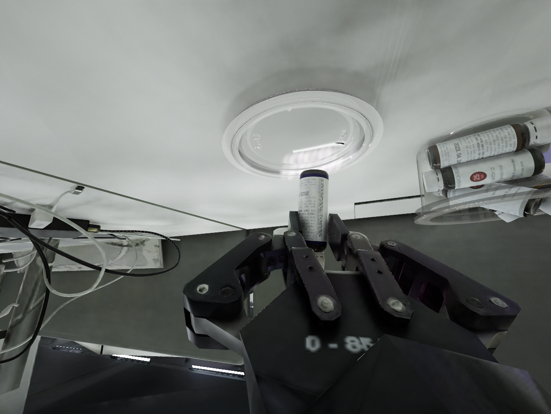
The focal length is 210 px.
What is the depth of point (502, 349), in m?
0.433
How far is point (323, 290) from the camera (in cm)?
7.8
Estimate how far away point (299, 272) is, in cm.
8.8
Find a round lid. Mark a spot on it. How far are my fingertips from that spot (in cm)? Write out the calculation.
Where the fingertips would meet: pixel (311, 223), depth: about 17.4 cm
Round lid: pixel (304, 143), depth: about 19.3 cm
Ahead = object depth - fingertip depth = 19.3 - 17.4 = 1.9 cm
Right of the fingertips: about -0.2 cm
Down from the fingertips: about -7.2 cm
Distance = sqrt(ahead^2 + right^2 + down^2) = sqrt(1.9^2 + (-0.2)^2 + (-7.2)^2) = 7.4 cm
